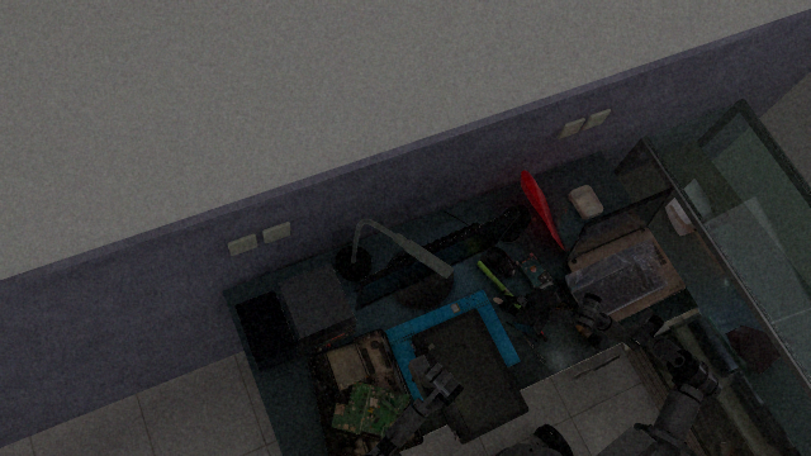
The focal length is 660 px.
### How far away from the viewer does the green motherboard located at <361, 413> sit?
about 1.9 meters

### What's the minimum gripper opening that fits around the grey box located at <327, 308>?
about 0.2 meters

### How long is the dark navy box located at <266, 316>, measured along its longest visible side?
about 0.2 meters

